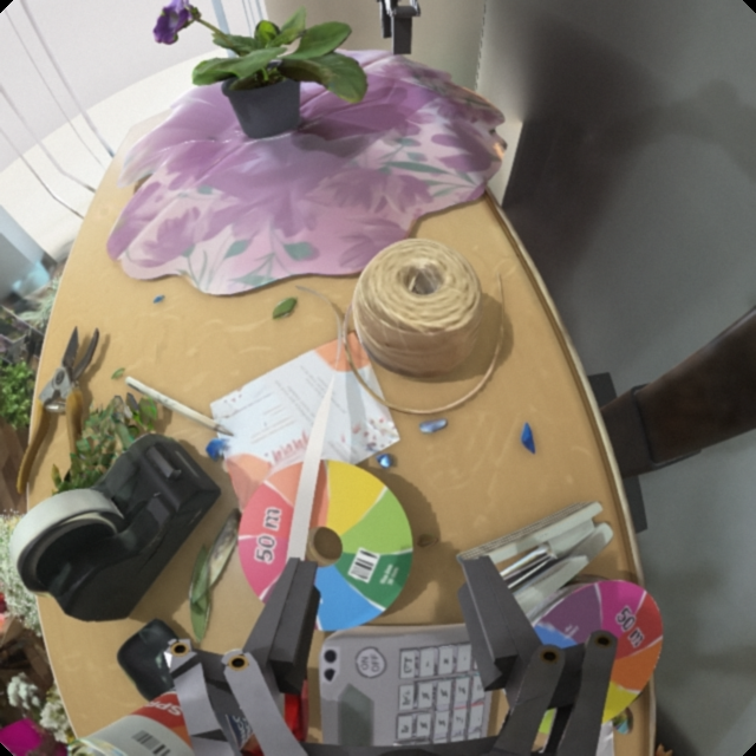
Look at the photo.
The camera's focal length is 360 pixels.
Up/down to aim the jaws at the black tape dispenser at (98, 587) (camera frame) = down
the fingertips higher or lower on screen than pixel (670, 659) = higher
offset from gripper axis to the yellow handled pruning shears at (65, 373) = left: 35.5 centimetres; up: 6.8 centimetres
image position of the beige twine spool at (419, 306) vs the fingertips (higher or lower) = higher
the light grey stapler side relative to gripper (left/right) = right
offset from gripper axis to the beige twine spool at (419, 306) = right: 2.2 centimetres; up: 11.9 centimetres
